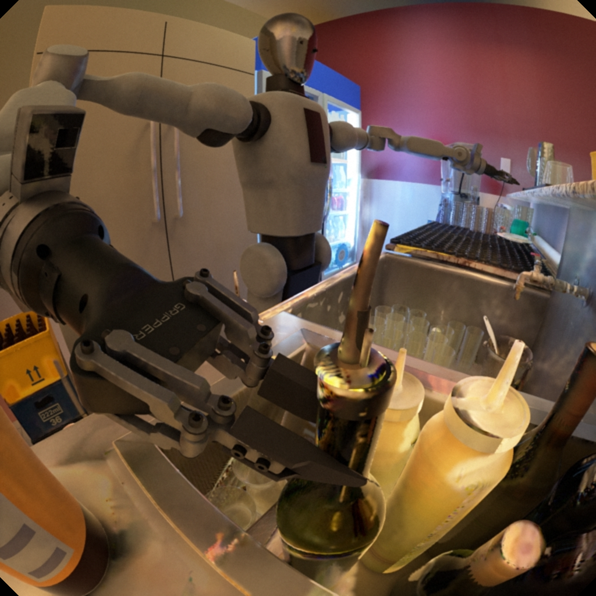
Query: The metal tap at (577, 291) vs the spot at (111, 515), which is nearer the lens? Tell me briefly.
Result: Closer: the spot at (111, 515)
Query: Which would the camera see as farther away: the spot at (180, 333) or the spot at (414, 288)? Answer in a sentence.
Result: The spot at (414, 288) is further away.
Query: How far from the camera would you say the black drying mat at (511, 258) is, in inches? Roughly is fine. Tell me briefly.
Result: Somewhere near 32 inches.
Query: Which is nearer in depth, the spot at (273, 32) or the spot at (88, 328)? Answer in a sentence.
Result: Pretty sure it's the spot at (88, 328).
